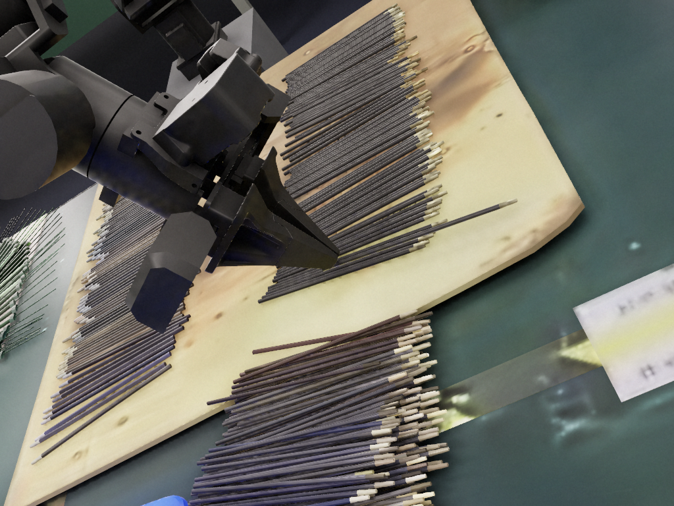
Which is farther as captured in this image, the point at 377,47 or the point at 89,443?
the point at 377,47

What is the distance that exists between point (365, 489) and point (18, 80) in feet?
0.842

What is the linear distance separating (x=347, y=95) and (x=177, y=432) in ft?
1.077

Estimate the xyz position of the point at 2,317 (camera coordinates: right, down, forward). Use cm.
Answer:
(-35.0, 6.7, 79.0)

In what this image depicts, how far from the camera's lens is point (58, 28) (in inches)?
15.90

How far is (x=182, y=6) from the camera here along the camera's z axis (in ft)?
3.002

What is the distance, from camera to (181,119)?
1.329ft

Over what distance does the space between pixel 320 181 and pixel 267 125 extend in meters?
0.085

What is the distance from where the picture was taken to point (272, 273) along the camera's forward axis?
1.805 ft

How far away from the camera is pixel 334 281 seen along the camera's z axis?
1.643ft

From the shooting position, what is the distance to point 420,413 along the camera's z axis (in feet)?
1.268

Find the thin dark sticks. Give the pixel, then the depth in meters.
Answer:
(320, 360), 0.449 meters

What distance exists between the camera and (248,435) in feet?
1.476

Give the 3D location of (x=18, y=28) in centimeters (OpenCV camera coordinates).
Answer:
(-16.7, -11.8, 39.6)

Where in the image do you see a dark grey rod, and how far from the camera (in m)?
(307, 144), 0.650 m

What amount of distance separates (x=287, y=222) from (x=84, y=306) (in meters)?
0.302

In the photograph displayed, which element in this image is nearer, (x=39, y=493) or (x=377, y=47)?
(x=39, y=493)

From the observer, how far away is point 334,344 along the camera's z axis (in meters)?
0.451

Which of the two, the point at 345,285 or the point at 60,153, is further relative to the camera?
the point at 345,285

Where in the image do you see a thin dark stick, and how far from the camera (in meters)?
(341, 262), 0.479 meters
